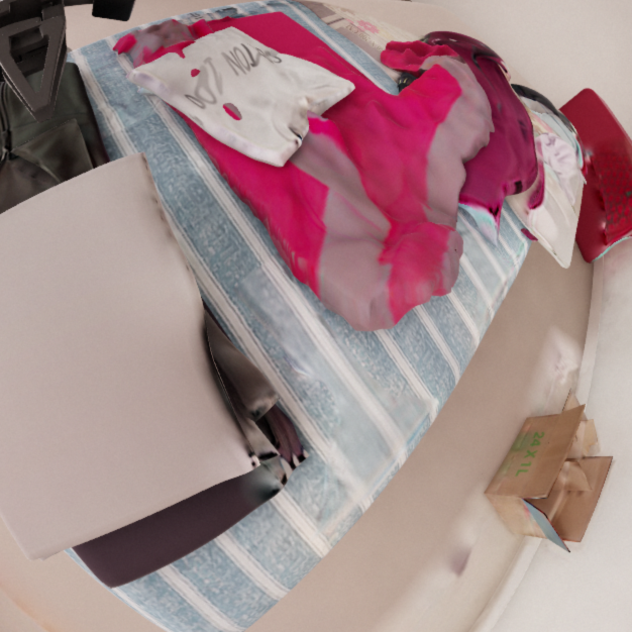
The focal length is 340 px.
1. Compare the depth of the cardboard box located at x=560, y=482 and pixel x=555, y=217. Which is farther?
The cardboard box located at x=560, y=482.
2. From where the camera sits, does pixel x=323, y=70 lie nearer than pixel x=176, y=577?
No.
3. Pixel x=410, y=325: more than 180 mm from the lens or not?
Yes.
